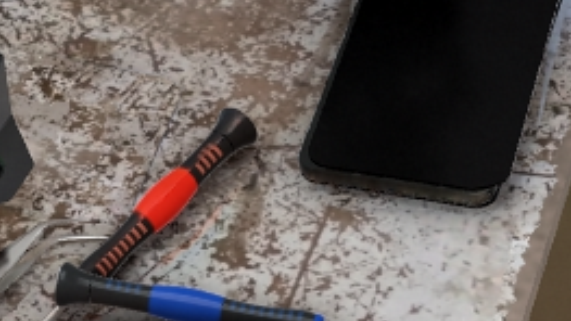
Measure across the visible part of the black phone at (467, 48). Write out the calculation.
Real size ≈ 7.4 cm
Edge pixels: (352, 15), (540, 70)
Size in pixels = √((540 - 352)² + (70 - 15)²) = 196 px
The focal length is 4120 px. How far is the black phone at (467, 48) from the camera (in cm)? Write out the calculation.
Distance = focal length · real size / size in pixels = 4120 · 7.4 / 196 = 155.6 cm
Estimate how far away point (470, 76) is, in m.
1.474
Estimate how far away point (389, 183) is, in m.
1.440
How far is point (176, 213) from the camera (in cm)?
143.9
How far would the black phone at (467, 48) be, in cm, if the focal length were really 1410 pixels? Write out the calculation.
Distance = focal length · real size / size in pixels = 1410 · 7.4 / 196 = 53.2 cm
